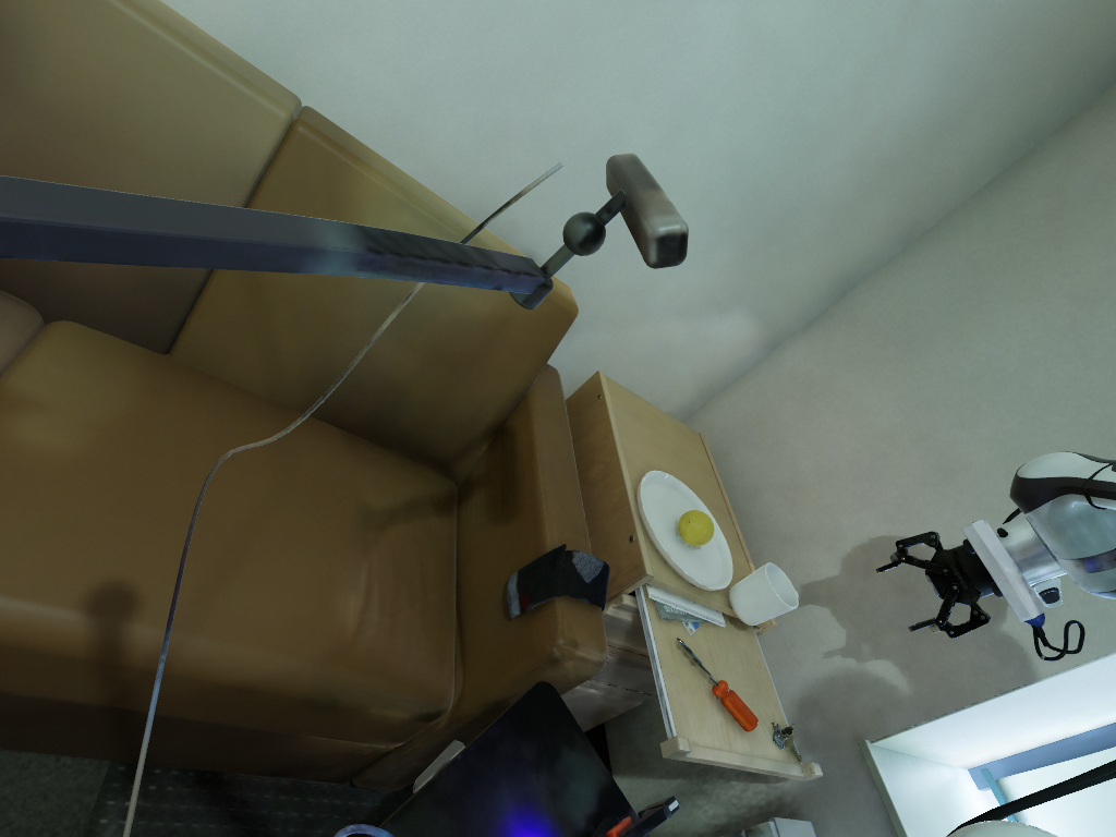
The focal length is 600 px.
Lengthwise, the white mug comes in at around 12.8 cm.
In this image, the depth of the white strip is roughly 107.2 cm.
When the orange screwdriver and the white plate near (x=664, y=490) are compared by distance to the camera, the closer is the orange screwdriver.
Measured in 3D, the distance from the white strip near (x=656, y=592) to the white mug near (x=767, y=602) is 21.3 cm.
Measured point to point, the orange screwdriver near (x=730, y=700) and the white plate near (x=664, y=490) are 41.1 cm apart.
